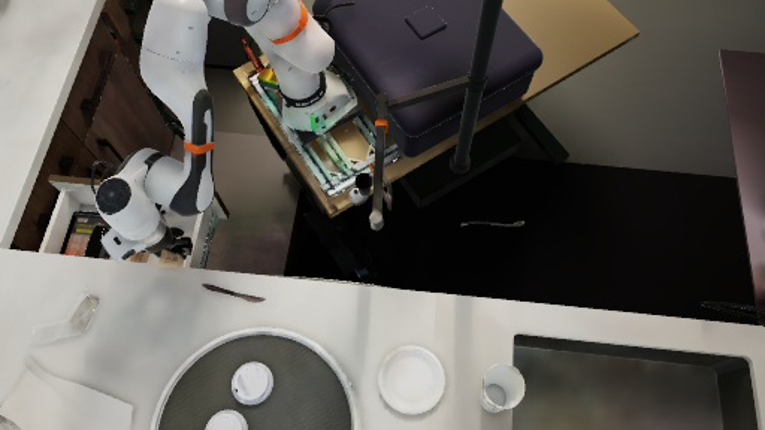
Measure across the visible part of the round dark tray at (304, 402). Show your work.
Actual size ≈ 39.8 cm
Edge pixels: (170, 378), (348, 378)
Size in pixels = 348 - 170 = 178 px
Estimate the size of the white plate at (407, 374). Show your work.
Actual size ≈ 15.3 cm
Edge pixels: (387, 355), (436, 404)
Size in pixels = sqrt((436 - 387)^2 + (404 - 355)^2) = 69 px
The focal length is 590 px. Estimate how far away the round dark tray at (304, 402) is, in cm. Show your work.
Distance from the camera = focal length * actual size / size in pixels = 590 * 39.8 / 178 = 131.9 cm
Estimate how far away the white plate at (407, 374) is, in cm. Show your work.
Distance from the camera = focal length * actual size / size in pixels = 590 * 15.3 / 69 = 130.8 cm
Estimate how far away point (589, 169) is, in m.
2.544
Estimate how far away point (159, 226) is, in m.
1.217
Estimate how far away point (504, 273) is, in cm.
235.3
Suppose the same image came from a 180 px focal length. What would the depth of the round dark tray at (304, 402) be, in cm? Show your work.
Distance from the camera = focal length * actual size / size in pixels = 180 * 39.8 / 178 = 40.2 cm
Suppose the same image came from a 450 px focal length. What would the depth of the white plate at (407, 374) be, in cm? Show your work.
Distance from the camera = focal length * actual size / size in pixels = 450 * 15.3 / 69 = 99.8 cm
